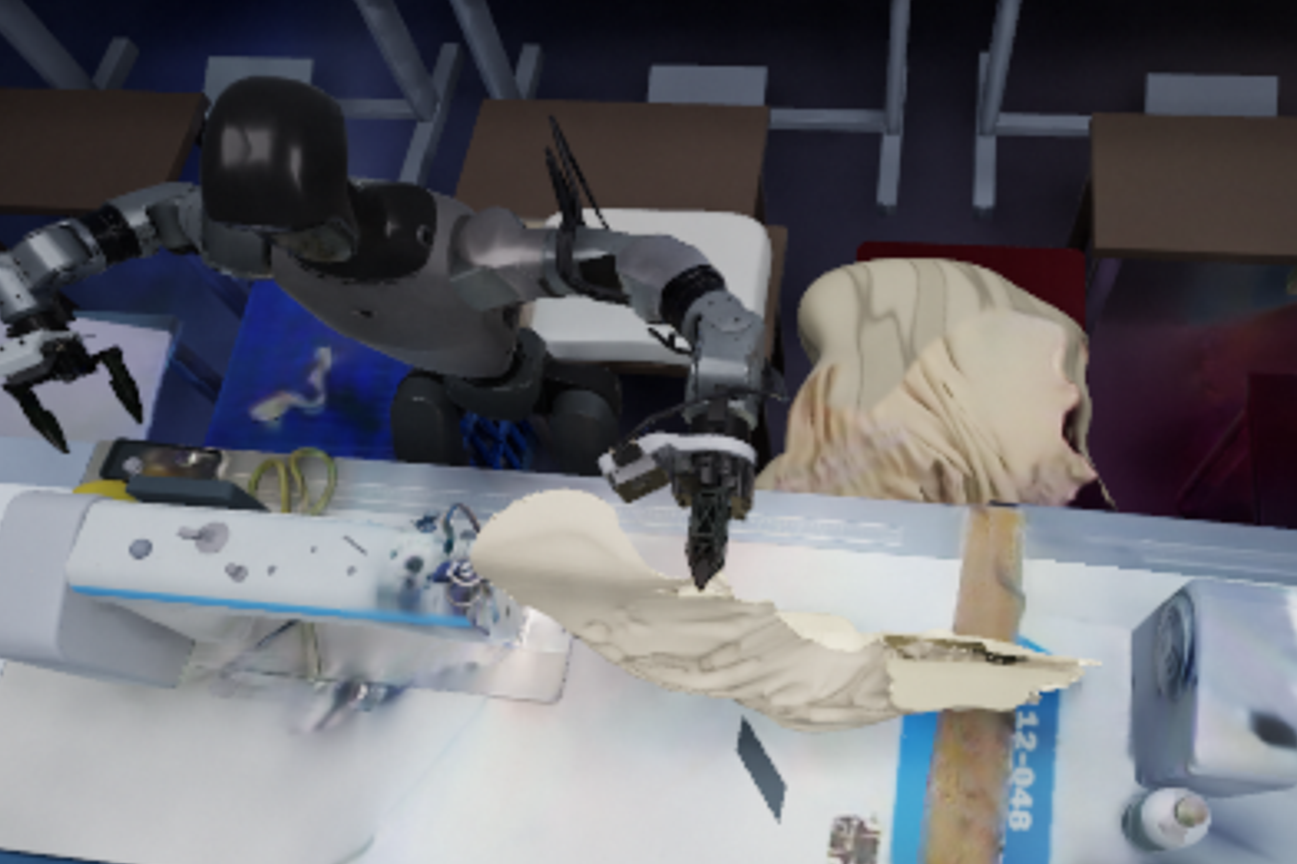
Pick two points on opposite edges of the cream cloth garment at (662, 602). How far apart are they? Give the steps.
Physical span ≈ 46.4 cm
Opposite edges: (476, 541), (981, 708)
Span in pixels = sqrt((981 - 476)^2 + (708 - 541)^2) = 532 px
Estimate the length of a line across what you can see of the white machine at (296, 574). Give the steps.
Physical span ≈ 10.5 cm
Opposite edges: (292, 618), (303, 516)
Span in pixels = sqrt((303 - 292)^2 + (618 - 516)^2) = 103 px
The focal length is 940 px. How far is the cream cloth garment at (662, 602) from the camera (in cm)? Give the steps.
Depth = focal length * physical span / span in pixels = 940 * 46.4 / 532 = 82.0 cm
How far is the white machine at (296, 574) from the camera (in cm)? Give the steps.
Depth = focal length * physical span / span in pixels = 940 * 10.5 / 103 = 95.8 cm
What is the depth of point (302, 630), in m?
1.16
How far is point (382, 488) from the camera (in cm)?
122.1
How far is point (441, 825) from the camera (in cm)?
105.5
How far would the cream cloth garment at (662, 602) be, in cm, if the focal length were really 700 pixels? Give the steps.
Depth = focal length * physical span / span in pixels = 700 * 46.4 / 532 = 61.1 cm
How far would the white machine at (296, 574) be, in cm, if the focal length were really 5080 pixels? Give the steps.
Depth = focal length * physical span / span in pixels = 5080 * 10.5 / 103 = 517.9 cm
